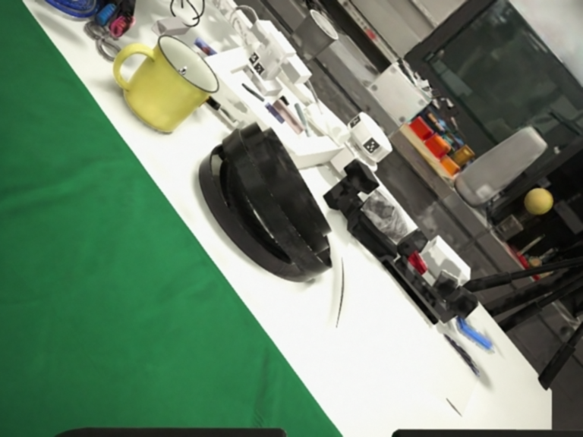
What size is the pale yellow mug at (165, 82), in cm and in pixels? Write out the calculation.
Real size ~ 11.0 cm
Edges: (130, 44), (192, 112)
Apparent size = sqrt((192 - 130)**2 + (112 - 44)**2) = 92 px
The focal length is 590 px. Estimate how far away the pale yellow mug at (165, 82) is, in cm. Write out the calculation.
Distance = focal length * real size / apparent size = 590 * 11.0 / 92 = 70.5 cm
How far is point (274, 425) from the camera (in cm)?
52.5
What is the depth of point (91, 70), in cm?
73.8
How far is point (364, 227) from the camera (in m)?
1.02
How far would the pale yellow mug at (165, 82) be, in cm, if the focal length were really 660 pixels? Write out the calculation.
Distance = focal length * real size / apparent size = 660 * 11.0 / 92 = 78.9 cm
